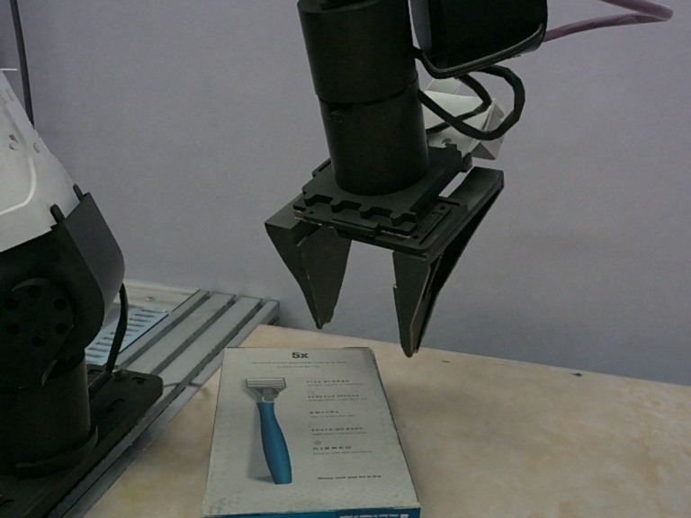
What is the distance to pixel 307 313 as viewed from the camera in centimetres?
70.5

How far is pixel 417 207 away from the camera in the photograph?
37.5 centimetres

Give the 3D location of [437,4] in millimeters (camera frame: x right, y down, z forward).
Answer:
(46, -127, 340)

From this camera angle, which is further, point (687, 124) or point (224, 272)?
point (224, 272)

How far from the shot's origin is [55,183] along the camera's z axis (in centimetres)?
36.1

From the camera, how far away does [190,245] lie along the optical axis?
0.718 meters

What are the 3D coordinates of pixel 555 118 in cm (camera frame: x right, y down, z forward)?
(18.0, -12.0, 58.3)

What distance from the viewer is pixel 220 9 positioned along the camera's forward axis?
630 millimetres

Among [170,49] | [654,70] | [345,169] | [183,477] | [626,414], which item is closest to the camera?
[345,169]

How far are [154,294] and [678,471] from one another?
0.502m

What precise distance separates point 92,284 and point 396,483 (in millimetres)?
194

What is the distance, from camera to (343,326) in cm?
69.8

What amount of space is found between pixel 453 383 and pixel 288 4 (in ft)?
1.190

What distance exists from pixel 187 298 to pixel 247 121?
0.626 feet

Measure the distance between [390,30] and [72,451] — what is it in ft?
0.966

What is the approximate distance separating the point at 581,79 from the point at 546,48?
1.55 inches

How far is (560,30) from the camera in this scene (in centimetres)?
44.5

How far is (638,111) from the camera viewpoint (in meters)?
0.566

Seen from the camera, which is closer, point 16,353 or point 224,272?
point 16,353

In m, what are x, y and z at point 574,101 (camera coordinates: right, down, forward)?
(0.193, -0.133, 0.575)

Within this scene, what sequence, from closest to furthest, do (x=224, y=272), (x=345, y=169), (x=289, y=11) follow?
(x=345, y=169) < (x=289, y=11) < (x=224, y=272)

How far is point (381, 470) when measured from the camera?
0.383 meters

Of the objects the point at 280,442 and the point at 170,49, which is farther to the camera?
the point at 170,49
